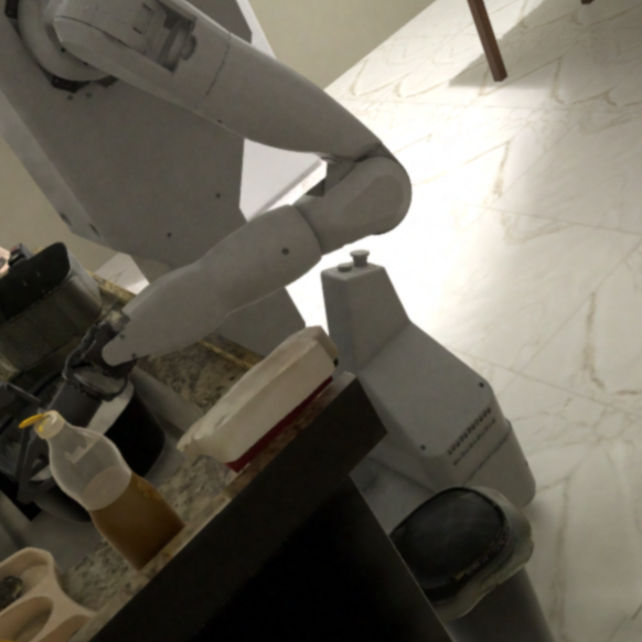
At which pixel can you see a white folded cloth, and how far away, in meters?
(246, 398), 0.854 meters

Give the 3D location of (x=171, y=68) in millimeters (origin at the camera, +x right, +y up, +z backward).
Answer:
(-190, 321, -1058)

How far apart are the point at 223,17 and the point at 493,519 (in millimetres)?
904

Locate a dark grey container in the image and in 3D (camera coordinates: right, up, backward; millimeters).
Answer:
(41,290), at (-531, 58, -1576)

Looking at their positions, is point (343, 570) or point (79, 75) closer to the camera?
point (343, 570)

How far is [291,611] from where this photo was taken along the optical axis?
957 millimetres

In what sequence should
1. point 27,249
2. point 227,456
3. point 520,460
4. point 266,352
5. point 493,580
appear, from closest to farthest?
point 227,456 → point 493,580 → point 266,352 → point 27,249 → point 520,460

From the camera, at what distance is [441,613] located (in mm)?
1316

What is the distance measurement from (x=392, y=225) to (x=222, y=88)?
314 mm

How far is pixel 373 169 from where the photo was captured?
1.170 m

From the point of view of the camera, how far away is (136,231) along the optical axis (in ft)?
4.166

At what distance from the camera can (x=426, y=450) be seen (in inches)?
63.05

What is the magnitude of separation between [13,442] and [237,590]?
63.2cm

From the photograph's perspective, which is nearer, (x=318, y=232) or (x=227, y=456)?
(x=227, y=456)

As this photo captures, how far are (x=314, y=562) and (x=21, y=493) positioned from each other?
1.276ft

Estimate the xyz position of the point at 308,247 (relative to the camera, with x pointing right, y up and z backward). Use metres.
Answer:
(-0.018, 0.102, -1.155)

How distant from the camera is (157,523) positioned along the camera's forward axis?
0.851 metres

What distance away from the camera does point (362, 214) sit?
116.5 centimetres

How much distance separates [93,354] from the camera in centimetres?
109.4
